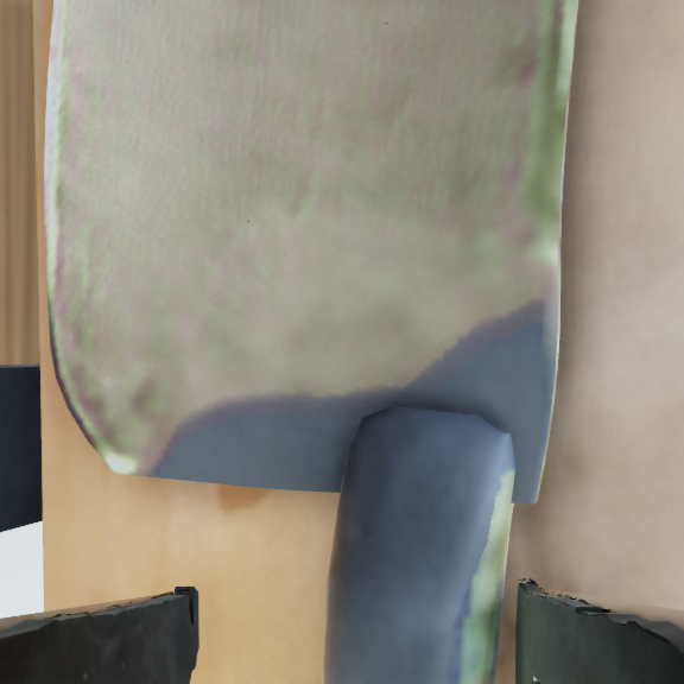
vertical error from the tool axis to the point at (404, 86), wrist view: 77 millimetres up
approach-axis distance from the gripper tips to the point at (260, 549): 26 millimetres
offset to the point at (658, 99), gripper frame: 42 millimetres right, then 74 millimetres up, then 7 millimetres forward
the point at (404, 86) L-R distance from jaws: 7 millimetres right
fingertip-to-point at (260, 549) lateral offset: 19 millimetres left
